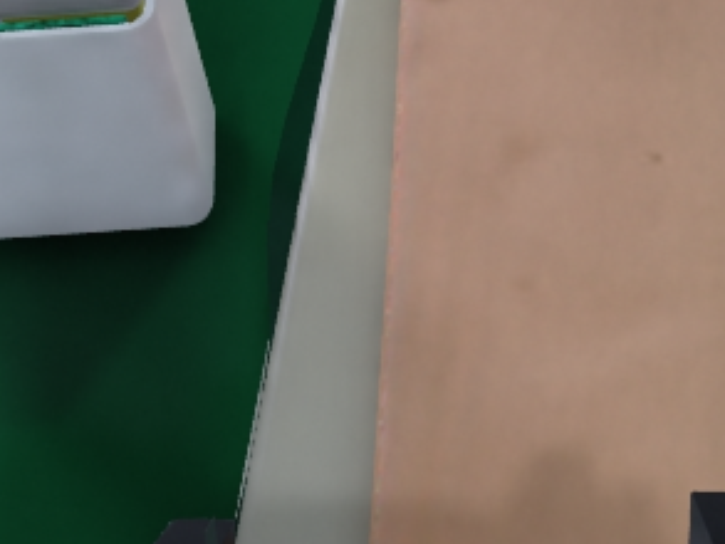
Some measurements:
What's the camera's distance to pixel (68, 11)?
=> 26.1cm
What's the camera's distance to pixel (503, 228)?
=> 28.0cm
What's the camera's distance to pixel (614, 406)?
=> 26.0cm
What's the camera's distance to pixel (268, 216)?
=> 29.7cm
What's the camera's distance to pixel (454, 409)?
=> 26.2cm
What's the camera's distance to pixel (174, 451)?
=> 27.3cm
